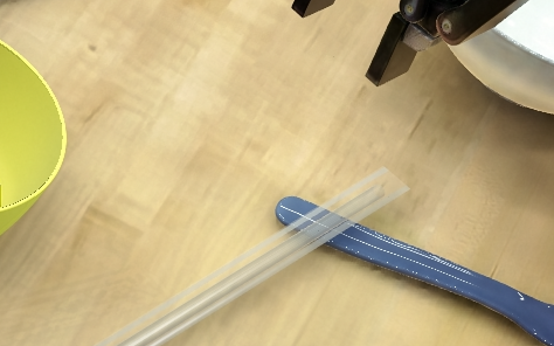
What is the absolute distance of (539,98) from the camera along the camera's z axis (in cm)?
130.1

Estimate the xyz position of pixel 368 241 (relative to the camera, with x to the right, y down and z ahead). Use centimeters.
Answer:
(4.1, 3.0, 124.3)

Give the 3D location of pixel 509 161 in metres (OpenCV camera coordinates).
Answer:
(0.110, -0.005, 1.323)

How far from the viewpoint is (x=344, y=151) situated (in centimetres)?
128.8

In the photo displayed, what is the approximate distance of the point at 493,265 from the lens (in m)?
1.267

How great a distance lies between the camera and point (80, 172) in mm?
1219

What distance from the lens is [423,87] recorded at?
4.401 feet

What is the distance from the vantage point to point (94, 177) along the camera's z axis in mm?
1220

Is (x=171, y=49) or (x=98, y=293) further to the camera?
(x=171, y=49)

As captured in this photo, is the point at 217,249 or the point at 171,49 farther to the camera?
the point at 171,49

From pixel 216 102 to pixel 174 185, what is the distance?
2.53 inches

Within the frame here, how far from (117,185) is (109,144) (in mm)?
25

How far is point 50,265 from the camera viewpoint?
1.173 m

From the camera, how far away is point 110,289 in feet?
3.856

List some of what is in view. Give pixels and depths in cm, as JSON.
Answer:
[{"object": "blue plastic utensil", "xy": [552, 331], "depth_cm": 124.2}]

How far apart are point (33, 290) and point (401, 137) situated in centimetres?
22.8

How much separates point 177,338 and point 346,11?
0.256 meters

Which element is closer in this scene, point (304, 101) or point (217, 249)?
point (217, 249)
